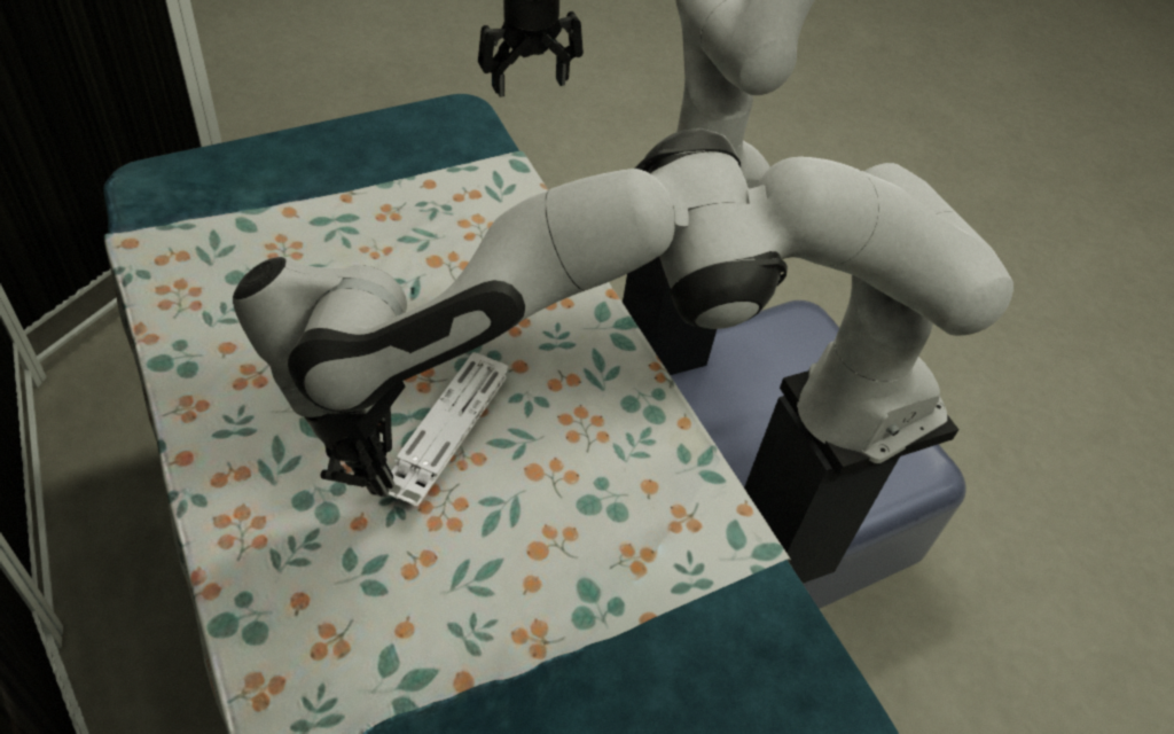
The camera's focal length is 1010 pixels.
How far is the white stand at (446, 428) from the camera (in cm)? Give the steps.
True span ≈ 6.1 cm
Edge pixels: (426, 415), (463, 440)
Apparent span = √((463 − 426)² + (440 − 415)²) = 45 px
Depth = focal length × true span ÷ apparent span = 1010 × 6.1 ÷ 45 = 136.9 cm
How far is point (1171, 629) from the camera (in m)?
2.164
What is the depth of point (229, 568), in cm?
126.0
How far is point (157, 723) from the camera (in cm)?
184.3
